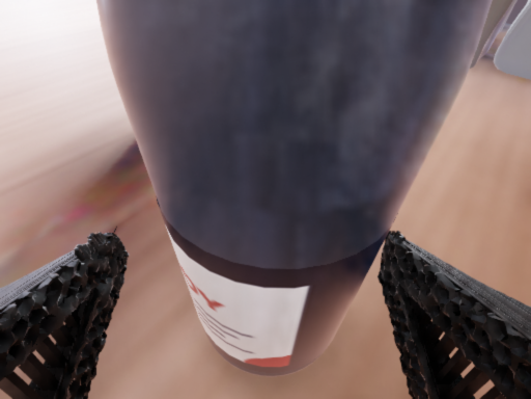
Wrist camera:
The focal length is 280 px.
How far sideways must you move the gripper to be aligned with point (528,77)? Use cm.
31.3 centimeters right

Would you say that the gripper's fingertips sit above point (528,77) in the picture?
no

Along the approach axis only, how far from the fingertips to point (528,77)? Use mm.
approximately 269 millimeters

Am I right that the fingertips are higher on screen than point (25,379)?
yes

